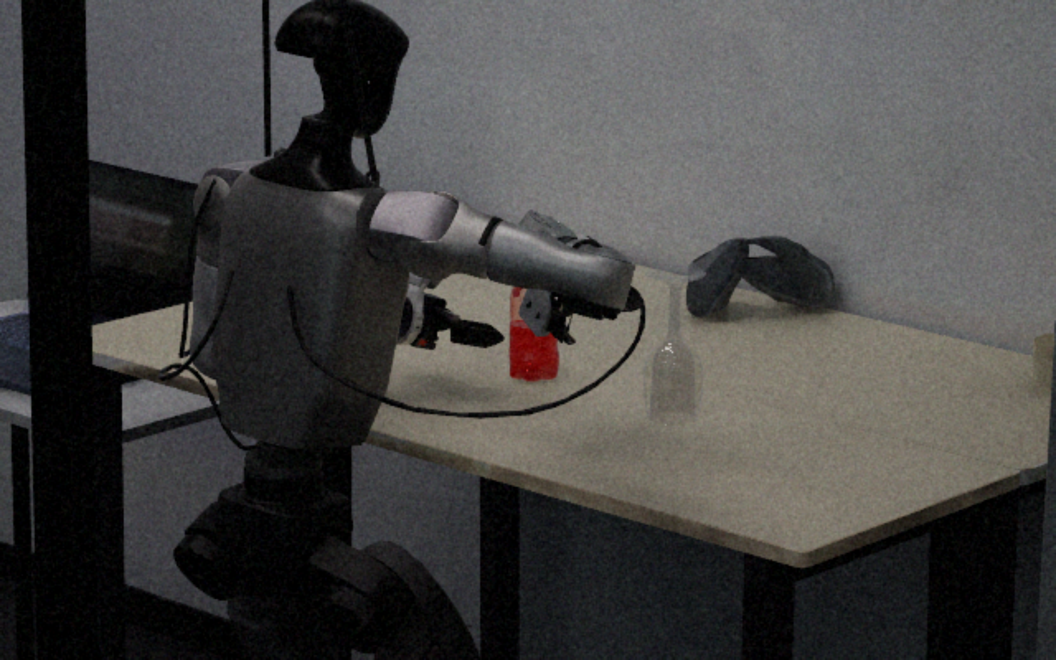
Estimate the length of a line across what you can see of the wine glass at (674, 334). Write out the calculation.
True size ~ 18.4 cm
Opposite edges: (673, 425), (675, 265)
Size in pixels = sqrt((675 - 673)**2 + (425 - 265)**2) = 160 px
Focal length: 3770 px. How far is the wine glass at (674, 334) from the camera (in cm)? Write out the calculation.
Distance = focal length * true size / size in pixels = 3770 * 18.4 / 160 = 433.6 cm
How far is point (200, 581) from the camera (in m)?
4.26
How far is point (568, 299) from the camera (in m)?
3.95
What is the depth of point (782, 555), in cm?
392.3
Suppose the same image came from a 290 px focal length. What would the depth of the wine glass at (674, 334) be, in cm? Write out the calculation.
Distance = focal length * true size / size in pixels = 290 * 18.4 / 160 = 33.4 cm
